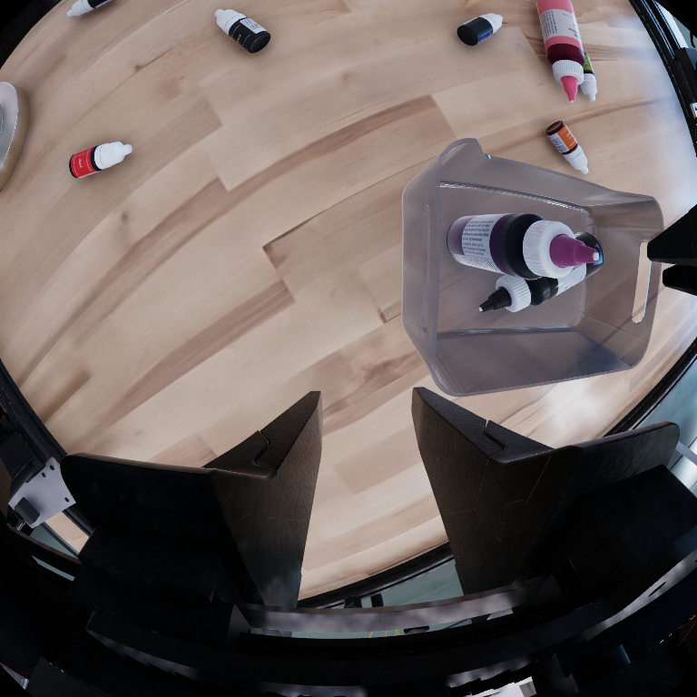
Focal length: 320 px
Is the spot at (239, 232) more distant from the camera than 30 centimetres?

no

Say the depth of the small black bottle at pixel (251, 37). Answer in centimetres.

13 centimetres

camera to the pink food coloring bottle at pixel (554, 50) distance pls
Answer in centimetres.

14 centimetres

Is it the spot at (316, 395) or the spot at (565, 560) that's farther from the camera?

the spot at (316, 395)

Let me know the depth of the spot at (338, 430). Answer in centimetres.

25 centimetres

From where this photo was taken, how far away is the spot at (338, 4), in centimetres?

14 centimetres

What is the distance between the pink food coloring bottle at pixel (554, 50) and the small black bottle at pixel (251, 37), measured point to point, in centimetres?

23 centimetres

